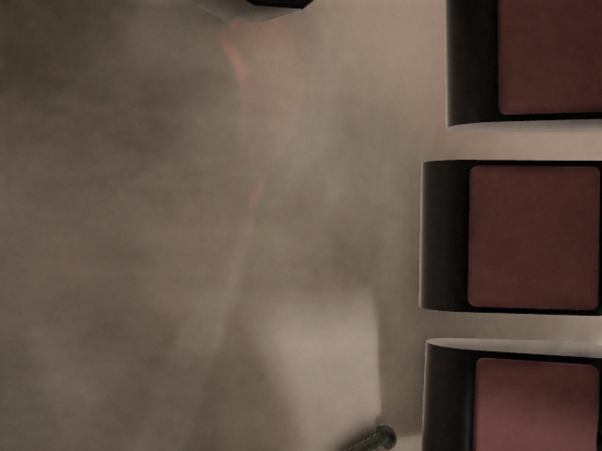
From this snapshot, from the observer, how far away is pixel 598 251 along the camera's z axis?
116 millimetres

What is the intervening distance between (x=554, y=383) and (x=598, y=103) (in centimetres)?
4.4

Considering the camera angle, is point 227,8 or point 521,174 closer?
point 227,8

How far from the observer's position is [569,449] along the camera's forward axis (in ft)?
0.37

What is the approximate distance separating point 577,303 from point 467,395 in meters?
0.02

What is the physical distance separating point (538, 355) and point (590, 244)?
20mm

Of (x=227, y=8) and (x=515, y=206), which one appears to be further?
(x=515, y=206)

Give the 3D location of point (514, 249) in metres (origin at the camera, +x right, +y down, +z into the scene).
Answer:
(0.035, 0.004, 0.118)

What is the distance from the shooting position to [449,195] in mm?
122

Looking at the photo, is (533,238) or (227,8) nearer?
(227,8)

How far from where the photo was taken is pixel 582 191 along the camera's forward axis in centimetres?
11.6

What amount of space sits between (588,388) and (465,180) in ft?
0.13

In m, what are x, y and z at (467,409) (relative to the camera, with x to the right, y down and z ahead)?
(0.027, 0.030, 0.116)

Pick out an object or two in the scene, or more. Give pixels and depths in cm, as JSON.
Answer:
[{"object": "screw", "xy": [372, 443], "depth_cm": 13.4}]

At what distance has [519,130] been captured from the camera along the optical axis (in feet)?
0.42

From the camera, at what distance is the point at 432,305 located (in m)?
0.12

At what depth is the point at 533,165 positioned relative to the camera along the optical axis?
0.12m

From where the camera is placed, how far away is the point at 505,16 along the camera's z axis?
11.3 centimetres
